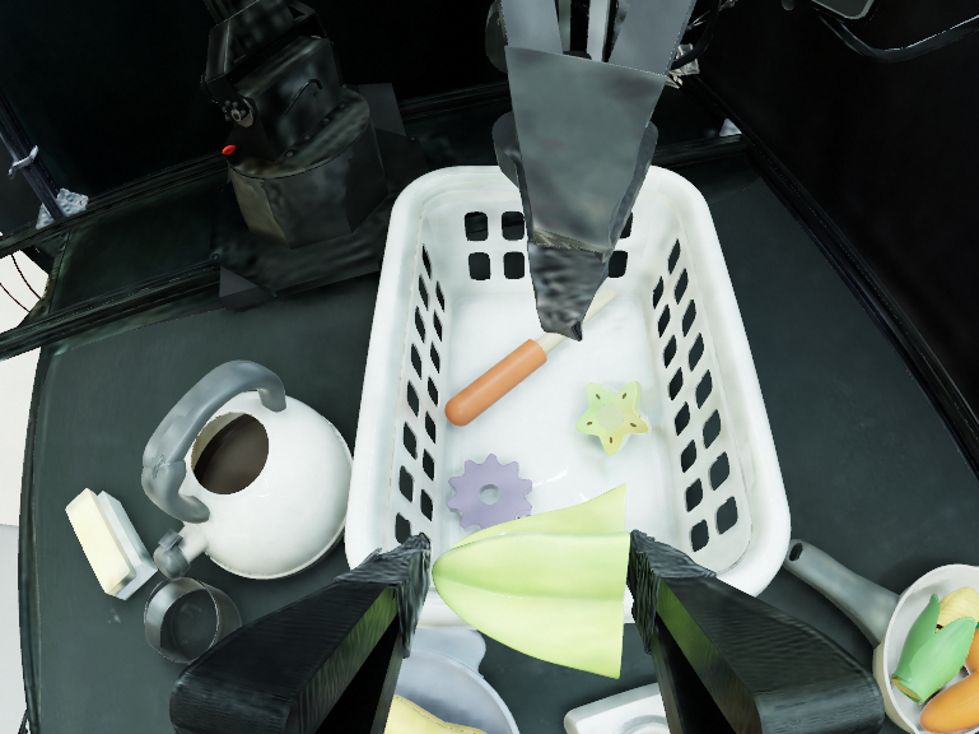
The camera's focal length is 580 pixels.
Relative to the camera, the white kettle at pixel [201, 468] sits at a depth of 35 cm.
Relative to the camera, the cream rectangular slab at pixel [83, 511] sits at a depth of 30 cm.
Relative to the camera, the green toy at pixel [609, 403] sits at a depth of 35 cm.
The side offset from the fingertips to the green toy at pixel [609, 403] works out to 5 cm right.
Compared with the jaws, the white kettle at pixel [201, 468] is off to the left.
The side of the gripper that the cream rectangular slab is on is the left.
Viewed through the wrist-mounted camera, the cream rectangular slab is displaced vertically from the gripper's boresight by 12 cm down.
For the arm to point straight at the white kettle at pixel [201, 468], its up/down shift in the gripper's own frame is 12 cm down.
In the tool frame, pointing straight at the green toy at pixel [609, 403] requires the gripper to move down.
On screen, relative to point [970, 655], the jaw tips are higher.
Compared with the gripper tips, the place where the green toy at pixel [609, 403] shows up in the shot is higher.
